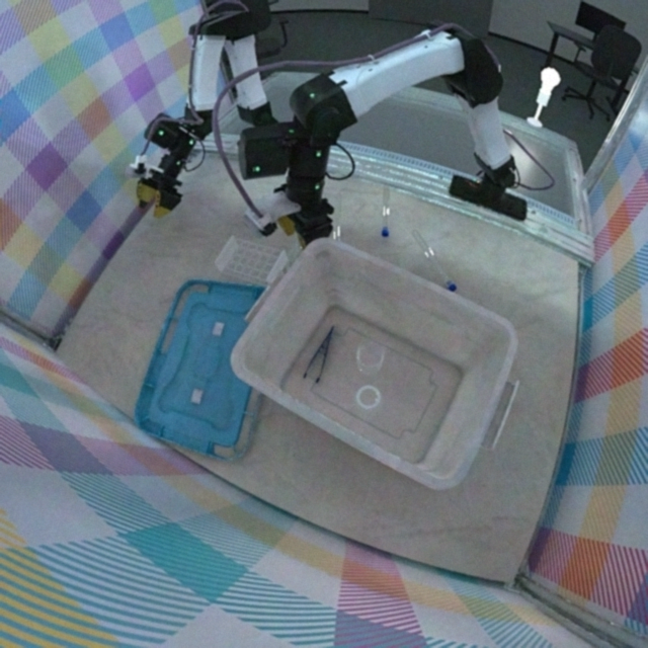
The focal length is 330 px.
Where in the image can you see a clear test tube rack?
(223, 257)

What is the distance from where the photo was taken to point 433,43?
297 millimetres

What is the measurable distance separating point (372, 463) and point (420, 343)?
21.9 centimetres

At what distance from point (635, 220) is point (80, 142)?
4.208 feet

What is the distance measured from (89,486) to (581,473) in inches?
27.85

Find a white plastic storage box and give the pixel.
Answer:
(460, 394)

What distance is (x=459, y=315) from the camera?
16.94 inches

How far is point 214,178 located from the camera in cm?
81.5

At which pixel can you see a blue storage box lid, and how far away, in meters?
(175, 396), 0.567 meters

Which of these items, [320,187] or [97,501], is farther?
[320,187]

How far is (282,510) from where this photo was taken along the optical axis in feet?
1.65

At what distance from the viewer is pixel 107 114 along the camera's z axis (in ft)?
1.96

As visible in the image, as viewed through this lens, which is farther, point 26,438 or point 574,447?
point 574,447

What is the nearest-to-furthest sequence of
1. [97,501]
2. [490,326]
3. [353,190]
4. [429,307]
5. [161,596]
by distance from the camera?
[161,596] < [97,501] < [490,326] < [429,307] < [353,190]

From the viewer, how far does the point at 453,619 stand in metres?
0.24

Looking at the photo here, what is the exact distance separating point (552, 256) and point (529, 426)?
401 millimetres

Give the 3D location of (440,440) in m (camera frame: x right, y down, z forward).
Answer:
(0.176, 0.176, 0.451)

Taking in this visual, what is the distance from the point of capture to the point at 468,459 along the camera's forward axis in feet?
1.08

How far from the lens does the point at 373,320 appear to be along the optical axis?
581 millimetres

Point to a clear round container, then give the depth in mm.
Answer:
(375, 353), 567 mm

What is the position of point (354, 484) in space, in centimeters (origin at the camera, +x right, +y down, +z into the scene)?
(5.0, 25.9, 48.4)
